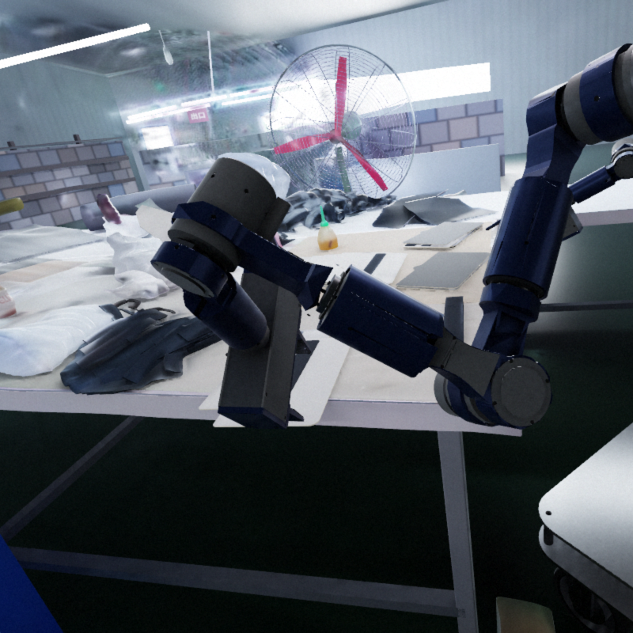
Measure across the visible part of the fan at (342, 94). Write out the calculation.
Real size: about 60.5 cm
Opposite edges: (338, 174), (346, 44)
Apparent size = sqrt((346 - 338)^2 + (174 - 44)^2) = 130 px
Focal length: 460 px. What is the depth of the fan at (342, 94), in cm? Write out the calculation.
Depth = focal length * real size / apparent size = 460 * 60.5 / 130 = 214.1 cm
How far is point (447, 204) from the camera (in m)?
1.940
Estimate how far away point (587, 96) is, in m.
0.446
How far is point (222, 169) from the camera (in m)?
0.340
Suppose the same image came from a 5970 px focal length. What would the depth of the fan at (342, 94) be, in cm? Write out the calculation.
Depth = focal length * real size / apparent size = 5970 * 60.5 / 130 = 2778.3 cm
